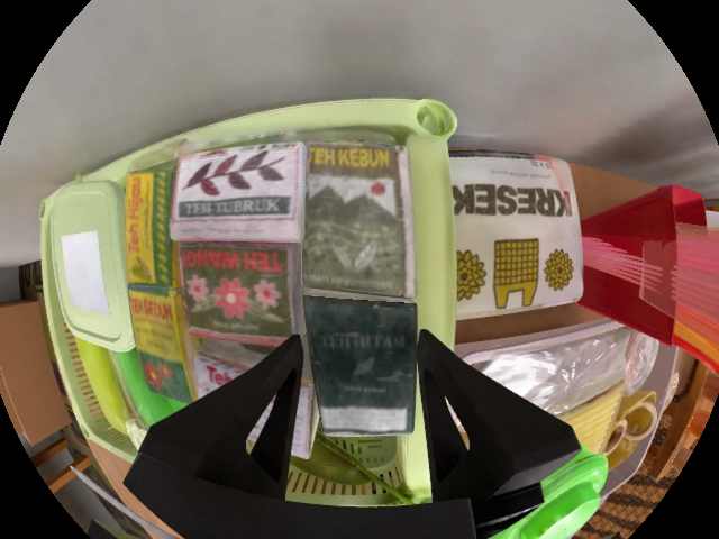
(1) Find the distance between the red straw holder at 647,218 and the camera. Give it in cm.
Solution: About 9.6 cm
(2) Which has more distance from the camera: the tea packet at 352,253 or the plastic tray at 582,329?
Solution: The plastic tray
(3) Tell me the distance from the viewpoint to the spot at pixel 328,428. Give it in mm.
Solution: About 119 mm
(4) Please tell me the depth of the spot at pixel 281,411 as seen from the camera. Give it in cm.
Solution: About 9.0 cm
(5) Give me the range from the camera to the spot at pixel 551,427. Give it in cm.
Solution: About 3.8 cm
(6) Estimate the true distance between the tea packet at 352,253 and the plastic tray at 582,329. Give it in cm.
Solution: About 18.9 cm
